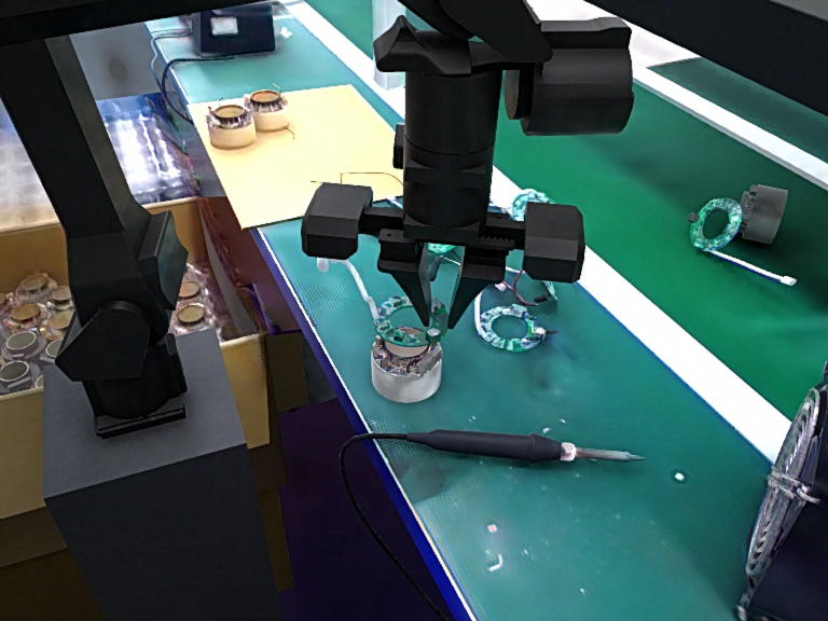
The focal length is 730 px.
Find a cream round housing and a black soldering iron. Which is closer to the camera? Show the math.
Cream round housing: at (235, 135), depth ≈ 87.6 cm
Black soldering iron: at (494, 446), depth ≈ 51.8 cm
Depths: 51.8 < 87.6
Answer: black soldering iron
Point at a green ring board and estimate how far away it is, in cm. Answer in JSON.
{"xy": [425, 337], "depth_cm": 53.7}
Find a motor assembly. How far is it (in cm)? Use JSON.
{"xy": [764, 202], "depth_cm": 72.4}
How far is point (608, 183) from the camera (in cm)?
85.2
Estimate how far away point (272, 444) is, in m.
0.98
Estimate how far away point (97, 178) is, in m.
0.43
